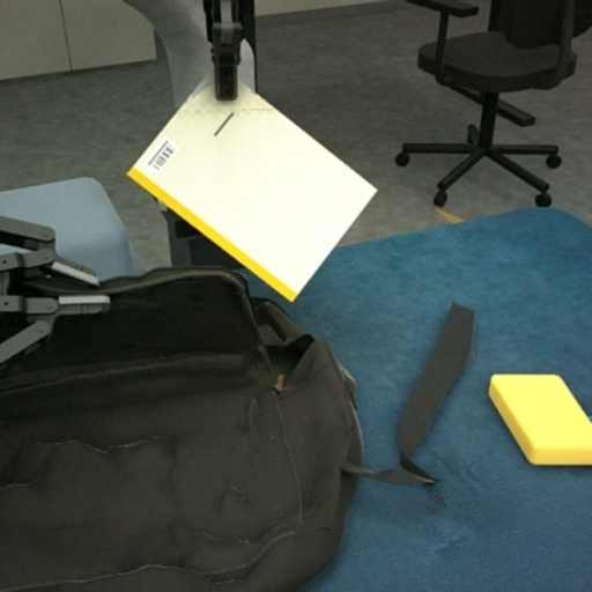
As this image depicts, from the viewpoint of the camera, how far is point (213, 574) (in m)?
0.604

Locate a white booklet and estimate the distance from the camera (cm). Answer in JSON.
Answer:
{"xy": [280, 220], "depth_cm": 80.3}

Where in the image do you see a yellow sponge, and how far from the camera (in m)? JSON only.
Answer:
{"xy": [540, 420], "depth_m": 0.748}

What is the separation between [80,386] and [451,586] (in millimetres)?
368

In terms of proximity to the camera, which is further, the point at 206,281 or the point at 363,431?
the point at 363,431

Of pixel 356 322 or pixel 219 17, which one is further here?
pixel 356 322

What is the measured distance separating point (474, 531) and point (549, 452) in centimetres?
11.1

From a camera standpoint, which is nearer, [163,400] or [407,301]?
[163,400]

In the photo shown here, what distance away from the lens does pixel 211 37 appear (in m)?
0.737

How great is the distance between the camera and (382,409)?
801mm

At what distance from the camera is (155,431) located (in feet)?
2.387

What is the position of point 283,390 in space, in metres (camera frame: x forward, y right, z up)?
(0.773, -0.012, -0.092)

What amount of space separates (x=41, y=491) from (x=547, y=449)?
449mm

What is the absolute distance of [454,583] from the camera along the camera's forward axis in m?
0.629

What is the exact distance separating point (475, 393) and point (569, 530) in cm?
18.4

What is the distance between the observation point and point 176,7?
955 millimetres

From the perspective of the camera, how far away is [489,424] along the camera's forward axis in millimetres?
782

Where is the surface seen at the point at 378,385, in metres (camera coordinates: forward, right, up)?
(0.833, 0.087, -0.094)

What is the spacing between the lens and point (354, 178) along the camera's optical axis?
0.813 metres
